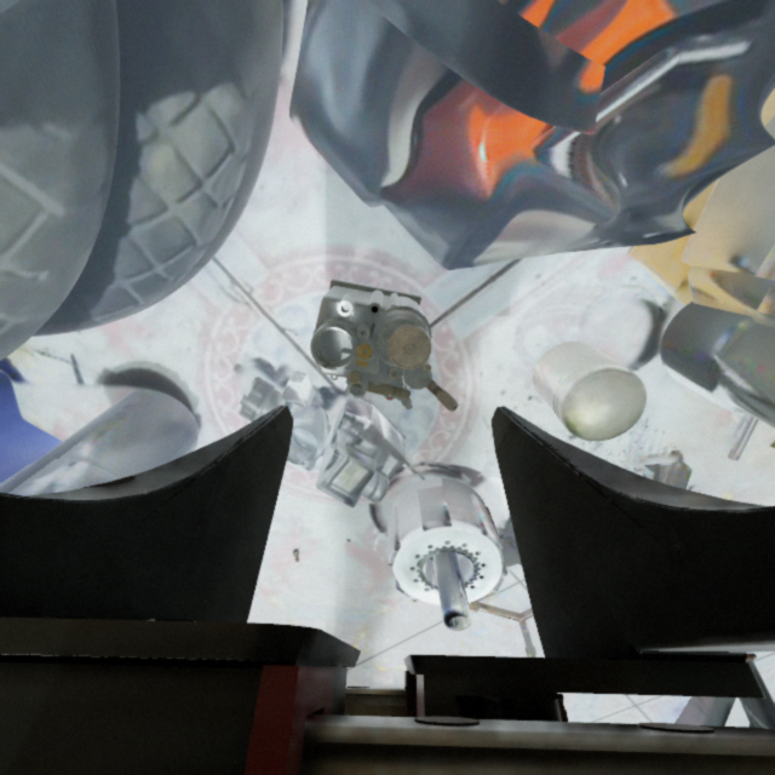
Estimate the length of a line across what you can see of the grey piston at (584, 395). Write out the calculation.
Actual span: about 5.8 cm
Edge pixels: (564, 426), (610, 357)
Span in the image = sqrt((610 - 564)^2 + (426 - 357)^2) = 83 px
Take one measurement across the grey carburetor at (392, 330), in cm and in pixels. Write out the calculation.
Actual span: about 7.5 cm
Edge pixels: (380, 394), (400, 290)
Span in the image = sqrt((400 - 380)^2 + (394 - 290)^2) = 106 px
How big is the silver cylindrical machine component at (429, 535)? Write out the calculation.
Actual span: about 11.3 cm
Edge pixels: (392, 506), (498, 588)
Span in the image = sqrt((498 - 392)^2 + (588 - 506)^2) = 134 px
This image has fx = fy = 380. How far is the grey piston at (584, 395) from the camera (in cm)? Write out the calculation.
Distance = focal length * actual span / span in the image = 380 * 5.8 / 83 = 26.6 cm
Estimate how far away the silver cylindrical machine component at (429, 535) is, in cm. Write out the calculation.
Distance = focal length * actual span / span in the image = 380 * 11.3 / 134 = 32.0 cm
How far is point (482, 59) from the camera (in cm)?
12.7
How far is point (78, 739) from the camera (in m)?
0.026
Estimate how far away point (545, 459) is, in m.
0.102
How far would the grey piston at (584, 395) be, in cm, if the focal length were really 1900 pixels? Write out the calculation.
Distance = focal length * actual span / span in the image = 1900 * 5.8 / 83 = 132.8 cm
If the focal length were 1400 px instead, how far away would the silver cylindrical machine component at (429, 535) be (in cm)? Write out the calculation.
Distance = focal length * actual span / span in the image = 1400 * 11.3 / 134 = 118.1 cm
